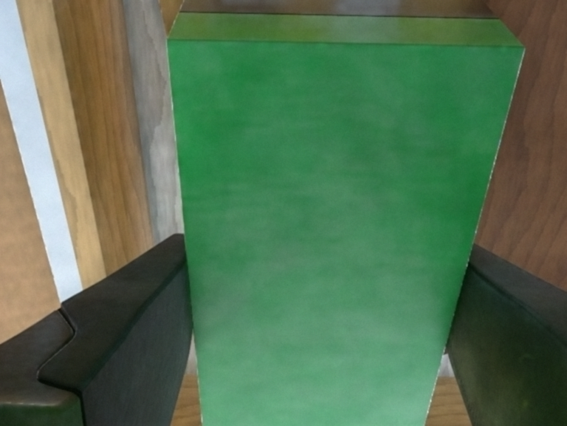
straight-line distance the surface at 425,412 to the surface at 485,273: 3.6cm
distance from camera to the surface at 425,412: 11.1cm
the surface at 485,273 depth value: 8.8cm
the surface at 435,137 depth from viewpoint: 7.7cm
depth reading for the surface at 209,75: 7.2cm
